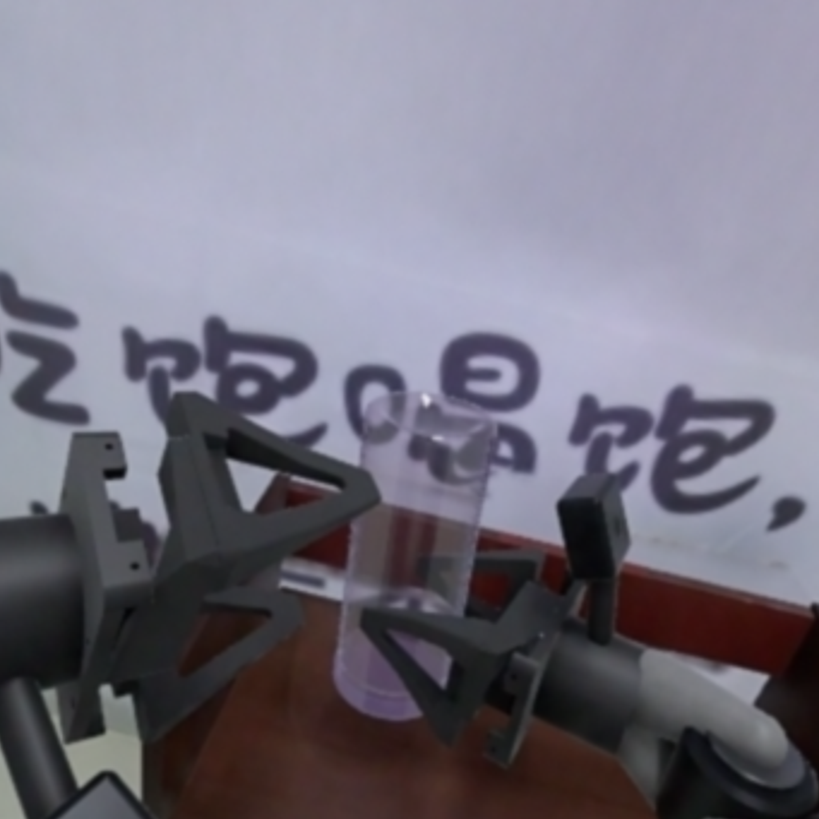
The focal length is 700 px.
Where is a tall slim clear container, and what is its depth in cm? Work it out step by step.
Location: (395, 539)
Edge pixels: (381, 717), (435, 393)
Size in the image = √((435 − 381)² + (717 − 393)²) = 328 px
True size ≈ 18.5 cm
Depth = focal length × true size ÷ size in the image = 700 × 18.5 ÷ 328 = 39.5 cm
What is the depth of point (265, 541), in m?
0.210
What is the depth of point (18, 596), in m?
0.206
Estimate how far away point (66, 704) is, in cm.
24.5
